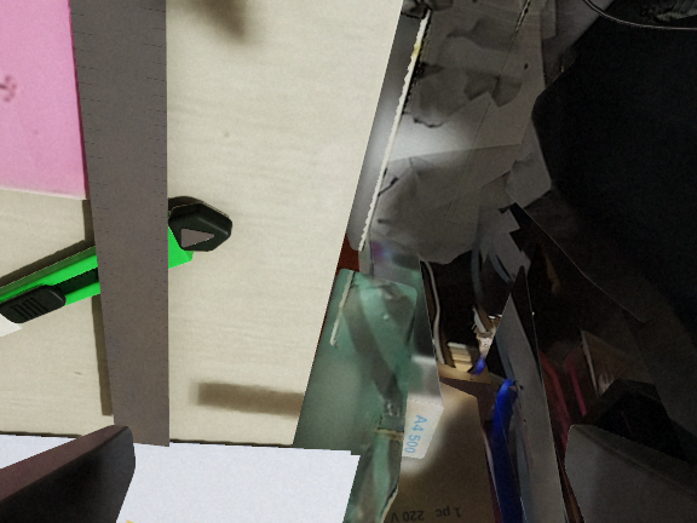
1. I'd like to know the distance between the silver metal ruler at pixel <136, 342> and the green craft knife at pixel <42, 294>. (Unit: mm)
41 millimetres
2. From the camera's point of view, which is nearer: the spot at pixel <408, 220> or the silver metal ruler at pixel <136, 342>?
the silver metal ruler at pixel <136, 342>
3. What is the distance between the camera and the spot at pixel <367, 310>? (Unit: mm)
784 millimetres
